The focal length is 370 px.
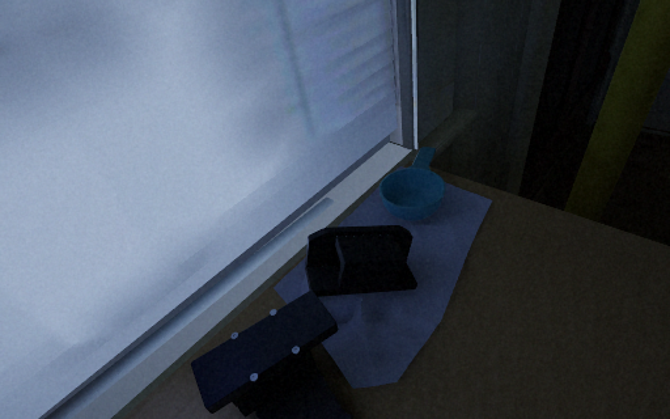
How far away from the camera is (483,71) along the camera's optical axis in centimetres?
68.1

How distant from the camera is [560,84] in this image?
1158 mm

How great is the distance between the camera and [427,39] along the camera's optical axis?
1.625 ft

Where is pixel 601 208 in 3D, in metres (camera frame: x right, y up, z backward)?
(0.509, 0.001, -0.716)

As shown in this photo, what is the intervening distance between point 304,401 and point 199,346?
0.496 feet

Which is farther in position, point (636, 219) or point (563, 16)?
point (636, 219)

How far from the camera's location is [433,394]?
0.281 m

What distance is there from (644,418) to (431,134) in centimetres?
43.2

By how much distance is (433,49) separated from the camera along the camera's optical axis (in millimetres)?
515

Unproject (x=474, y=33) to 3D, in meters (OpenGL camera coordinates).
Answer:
(0.224, 0.283, -0.602)

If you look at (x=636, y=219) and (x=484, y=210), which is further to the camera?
(x=636, y=219)

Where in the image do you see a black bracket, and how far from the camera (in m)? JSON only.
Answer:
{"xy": [372, 271], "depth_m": 0.322}

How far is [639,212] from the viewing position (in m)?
1.322

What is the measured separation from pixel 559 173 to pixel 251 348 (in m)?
1.607

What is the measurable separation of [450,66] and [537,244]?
1.053 ft

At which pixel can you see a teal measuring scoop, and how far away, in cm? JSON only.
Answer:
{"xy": [416, 202], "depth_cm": 43.7}

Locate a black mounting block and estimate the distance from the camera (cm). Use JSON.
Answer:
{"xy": [258, 367], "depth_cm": 25.1}

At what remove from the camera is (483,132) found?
31.22 inches

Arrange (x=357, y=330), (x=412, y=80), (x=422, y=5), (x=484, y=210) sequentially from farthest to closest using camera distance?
(x=412, y=80) → (x=422, y=5) → (x=484, y=210) → (x=357, y=330)

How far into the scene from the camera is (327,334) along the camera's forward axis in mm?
266
